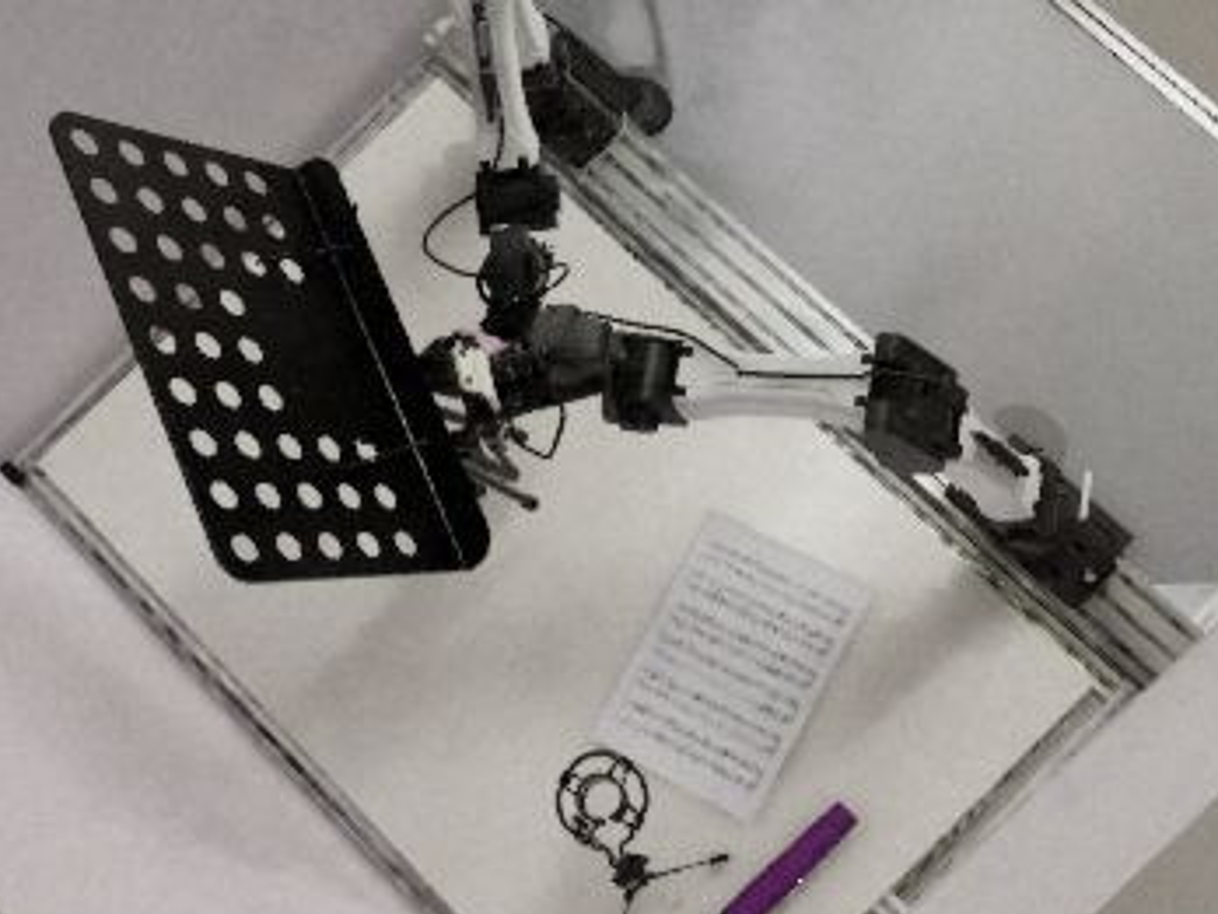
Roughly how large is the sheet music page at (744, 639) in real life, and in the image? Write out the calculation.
True span ≈ 29.9 cm
Edges: (670, 780), (790, 553)
Span in the image = √((790 - 670)² + (780 - 553)²) = 257 px
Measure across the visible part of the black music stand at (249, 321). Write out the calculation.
True span ≈ 41.1 cm
Edges: (130, 126), (403, 574)
Span in the image = √((403 - 130)² + (574 - 126)²) = 525 px
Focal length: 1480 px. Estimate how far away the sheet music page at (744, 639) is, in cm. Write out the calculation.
Distance from the camera = focal length · true span / span in the image = 1480 · 29.9 / 257 = 172.2 cm
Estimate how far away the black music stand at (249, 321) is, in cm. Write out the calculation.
Distance from the camera = focal length · true span / span in the image = 1480 · 41.1 / 525 = 115.9 cm
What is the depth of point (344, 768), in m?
1.749
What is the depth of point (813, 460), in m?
1.743
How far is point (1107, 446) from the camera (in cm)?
170.8
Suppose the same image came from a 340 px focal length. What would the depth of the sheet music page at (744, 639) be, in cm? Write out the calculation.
Distance from the camera = focal length · true span / span in the image = 340 · 29.9 / 257 = 39.6 cm
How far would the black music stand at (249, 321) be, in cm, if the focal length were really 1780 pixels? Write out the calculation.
Distance from the camera = focal length · true span / span in the image = 1780 · 41.1 / 525 = 139.3 cm
